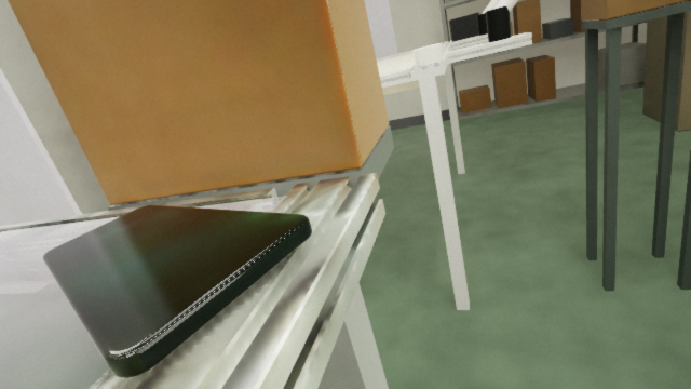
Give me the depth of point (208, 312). 122 millimetres
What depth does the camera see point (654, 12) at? 793 millimetres
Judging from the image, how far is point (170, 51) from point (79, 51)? 77 millimetres
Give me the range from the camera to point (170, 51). 242 millimetres
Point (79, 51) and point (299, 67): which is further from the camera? point (79, 51)
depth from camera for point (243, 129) 252 millimetres
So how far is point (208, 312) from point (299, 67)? 157 millimetres
